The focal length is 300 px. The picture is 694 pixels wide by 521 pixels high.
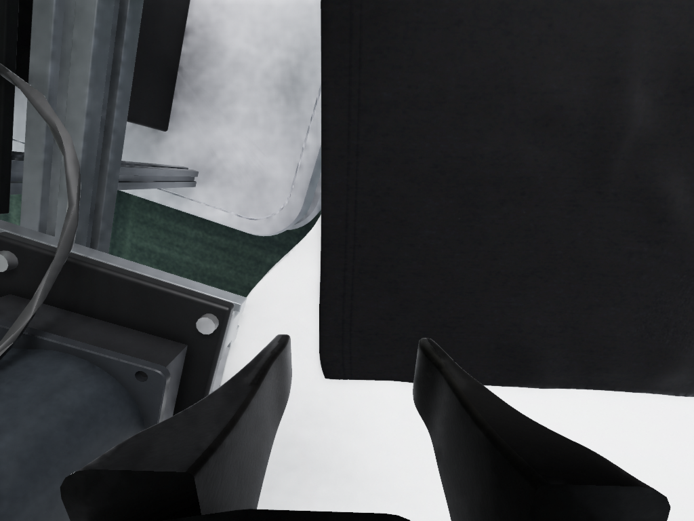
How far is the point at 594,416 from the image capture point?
0.690 ft

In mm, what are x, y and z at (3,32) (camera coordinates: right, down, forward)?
(-163, -108, 141)

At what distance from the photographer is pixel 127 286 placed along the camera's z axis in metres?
0.14

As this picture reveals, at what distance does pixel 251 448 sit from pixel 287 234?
885 mm

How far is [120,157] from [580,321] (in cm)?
30.9

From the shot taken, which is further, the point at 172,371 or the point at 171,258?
the point at 171,258

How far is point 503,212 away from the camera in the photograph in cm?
17.2

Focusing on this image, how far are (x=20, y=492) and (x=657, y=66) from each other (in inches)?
12.19

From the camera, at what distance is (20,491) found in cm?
8.5

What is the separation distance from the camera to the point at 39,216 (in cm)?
17.0

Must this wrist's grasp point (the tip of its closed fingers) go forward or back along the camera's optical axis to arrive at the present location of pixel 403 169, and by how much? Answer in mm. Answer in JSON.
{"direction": "forward", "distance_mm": 46}

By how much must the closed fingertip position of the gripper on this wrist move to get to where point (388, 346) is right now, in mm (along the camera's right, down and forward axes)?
(25, 17, 74)

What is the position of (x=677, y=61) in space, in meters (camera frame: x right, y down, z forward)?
(0.169, -0.102, 0.152)

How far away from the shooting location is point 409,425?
0.21m

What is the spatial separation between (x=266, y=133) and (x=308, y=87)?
0.11 meters

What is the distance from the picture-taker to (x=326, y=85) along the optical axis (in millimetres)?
156

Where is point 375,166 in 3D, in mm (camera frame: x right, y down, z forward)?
(16, -53, 166)

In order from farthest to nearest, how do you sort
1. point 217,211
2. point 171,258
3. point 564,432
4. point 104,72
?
point 171,258, point 217,211, point 564,432, point 104,72

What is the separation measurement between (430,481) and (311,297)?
0.17m

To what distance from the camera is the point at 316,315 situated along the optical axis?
7.57 inches

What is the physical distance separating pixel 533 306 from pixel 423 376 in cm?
12.2

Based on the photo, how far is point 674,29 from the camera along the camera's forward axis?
0.487 ft

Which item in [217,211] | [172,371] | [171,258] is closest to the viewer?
[172,371]

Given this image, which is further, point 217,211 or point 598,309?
point 217,211

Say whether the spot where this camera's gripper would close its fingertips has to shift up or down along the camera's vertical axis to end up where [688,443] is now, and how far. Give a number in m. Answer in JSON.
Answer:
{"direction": "down", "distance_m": 0.094}

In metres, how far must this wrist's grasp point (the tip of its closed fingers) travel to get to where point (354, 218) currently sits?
0.08

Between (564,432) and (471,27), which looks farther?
(564,432)
